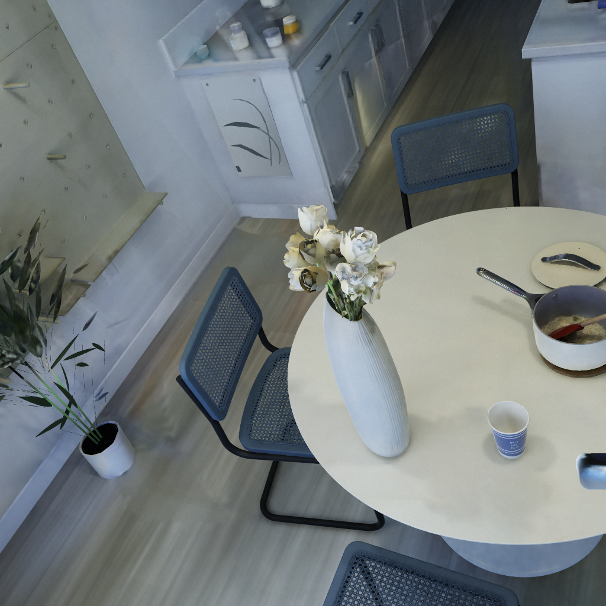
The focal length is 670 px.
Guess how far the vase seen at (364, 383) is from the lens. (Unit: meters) The vase seen at (364, 383) sits about 1.36 m away.
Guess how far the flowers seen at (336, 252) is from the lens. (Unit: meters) The flowers seen at (336, 252) sits about 1.24 m away.
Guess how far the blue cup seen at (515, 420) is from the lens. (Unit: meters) The blue cup seen at (515, 420) sits about 1.48 m away.
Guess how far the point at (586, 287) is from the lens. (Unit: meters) The point at (586, 287) sits about 1.63 m away.
